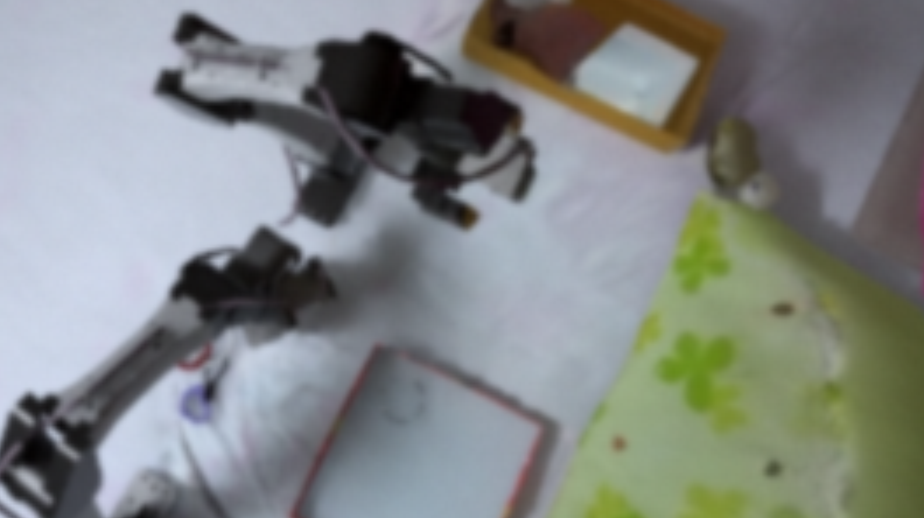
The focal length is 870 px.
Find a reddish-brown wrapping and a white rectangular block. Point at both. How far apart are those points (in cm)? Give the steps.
Reddish-brown wrapping: pixel (558, 26), depth ~ 131.3 cm
White rectangular block: pixel (635, 82), depth ~ 129.9 cm
Gap across the image ~ 14.2 cm
Depth gap = 131.3 - 129.9 = 1.4 cm
Distance = sqrt(gap across the image**2 + depth gap**2) = sqrt(14.2**2 + 1.4**2) = 14.3 cm
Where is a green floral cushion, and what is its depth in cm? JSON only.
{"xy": [743, 467], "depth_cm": 106.7}
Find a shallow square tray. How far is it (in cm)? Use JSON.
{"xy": [379, 502], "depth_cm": 122.9}
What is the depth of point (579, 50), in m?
1.31
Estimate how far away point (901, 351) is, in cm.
112.9
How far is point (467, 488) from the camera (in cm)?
122.3
